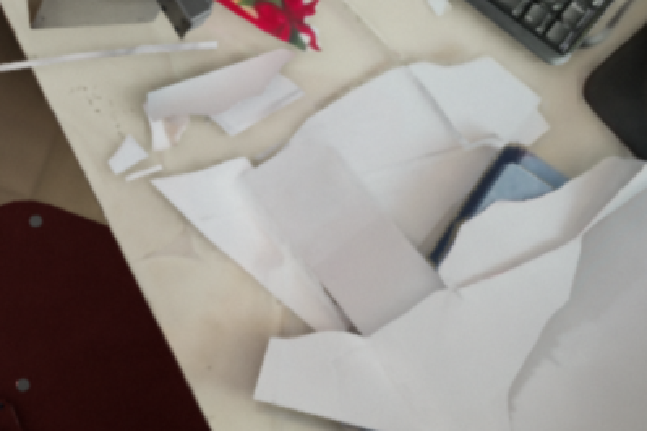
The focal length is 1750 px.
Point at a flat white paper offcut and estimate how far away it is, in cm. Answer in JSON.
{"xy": [409, 135], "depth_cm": 118.4}
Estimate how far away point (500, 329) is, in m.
1.137
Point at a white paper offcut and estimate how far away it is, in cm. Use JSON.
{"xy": [513, 274], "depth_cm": 114.6}
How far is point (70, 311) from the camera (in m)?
1.681
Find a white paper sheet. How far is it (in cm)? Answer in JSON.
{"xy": [597, 362], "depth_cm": 112.3}
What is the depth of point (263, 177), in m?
1.179
